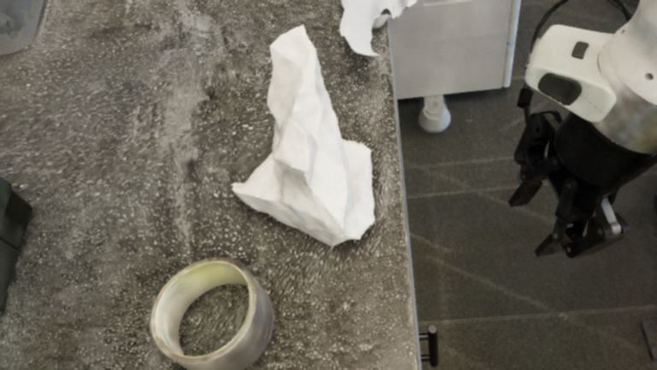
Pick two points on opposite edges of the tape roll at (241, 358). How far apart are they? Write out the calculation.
Physical span ~ 9.5 cm
Edge pixels: (151, 313), (273, 313)
Span in pixels = 273 - 151 = 122 px
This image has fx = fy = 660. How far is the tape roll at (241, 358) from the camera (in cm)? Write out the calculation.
Distance = focal length * physical span / span in pixels = 660 * 9.5 / 122 = 51.4 cm
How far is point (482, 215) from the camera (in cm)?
150.5
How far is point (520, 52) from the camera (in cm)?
171.4
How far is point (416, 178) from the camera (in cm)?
158.0
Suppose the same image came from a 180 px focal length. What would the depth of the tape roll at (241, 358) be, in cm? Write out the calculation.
Distance = focal length * physical span / span in pixels = 180 * 9.5 / 122 = 14.0 cm
